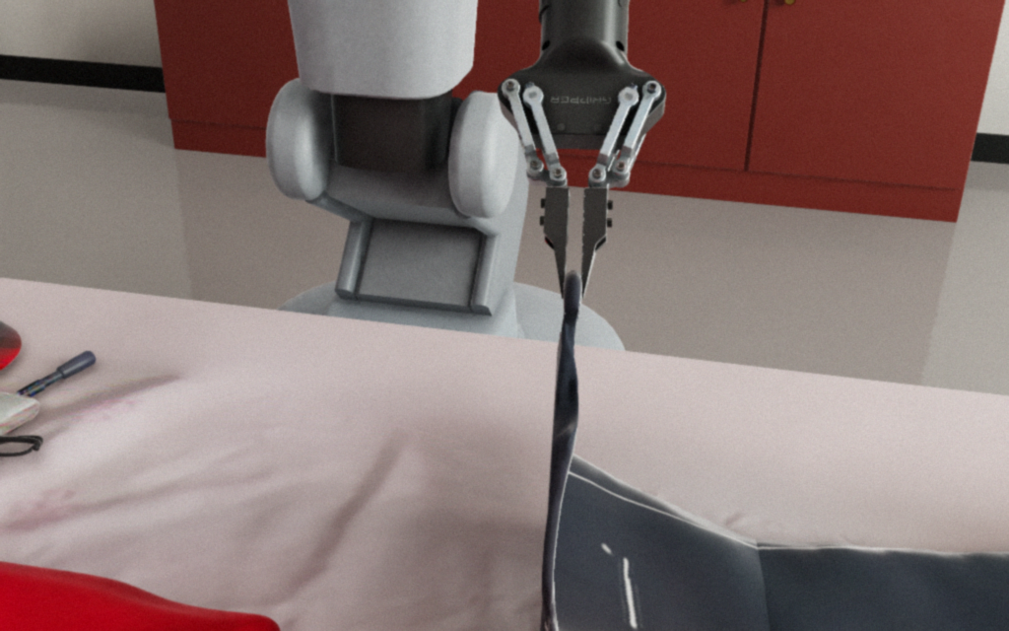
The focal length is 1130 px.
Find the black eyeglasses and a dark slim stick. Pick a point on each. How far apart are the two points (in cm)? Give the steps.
Black eyeglasses: at (13, 443), depth: about 88.7 cm
Dark slim stick: at (32, 388), depth: about 97.1 cm
Difference across the image: about 4.2 cm
Depth difference = 97.1 - 88.7 = 8.4 cm
Straight-line distance = sqrt(difference across the image^2 + depth difference^2) = sqrt(4.2^2 + 8.4^2) = 9.4 cm
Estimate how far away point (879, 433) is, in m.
0.942
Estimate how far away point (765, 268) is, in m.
2.416
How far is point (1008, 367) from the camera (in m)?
2.060
